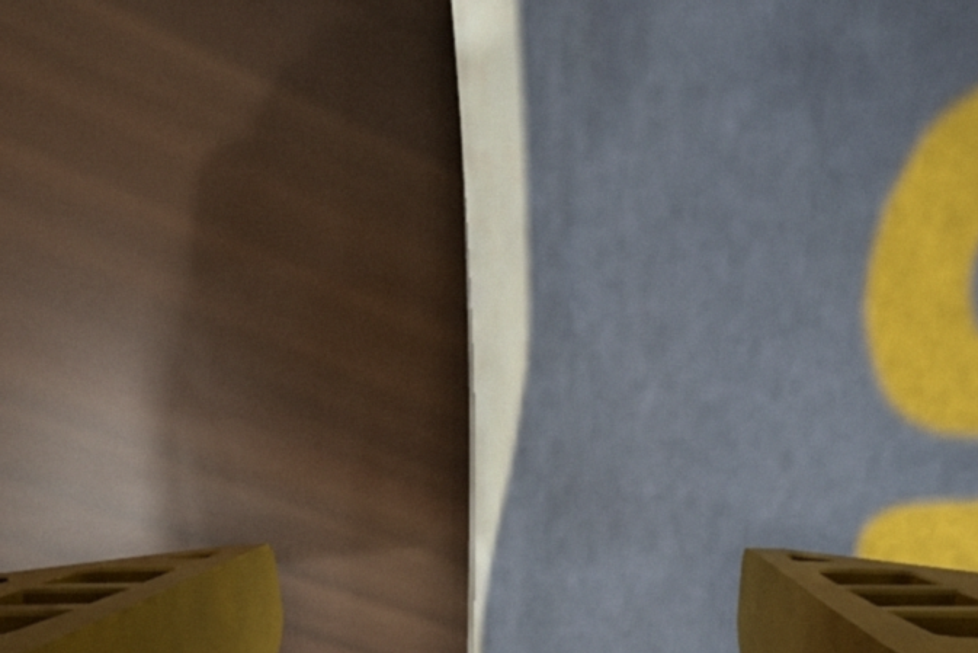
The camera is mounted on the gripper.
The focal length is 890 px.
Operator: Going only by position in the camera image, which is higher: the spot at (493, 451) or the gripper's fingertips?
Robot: the spot at (493, 451)
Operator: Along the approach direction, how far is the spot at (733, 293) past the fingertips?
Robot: 0.5 inches
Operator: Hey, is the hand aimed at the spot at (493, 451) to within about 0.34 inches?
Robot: no
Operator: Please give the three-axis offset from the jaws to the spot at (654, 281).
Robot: right by 0.8 inches; up by 1.7 inches; forward by 0.4 inches
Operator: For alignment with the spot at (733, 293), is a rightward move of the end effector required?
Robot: yes
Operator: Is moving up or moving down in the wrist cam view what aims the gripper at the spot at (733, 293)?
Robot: up
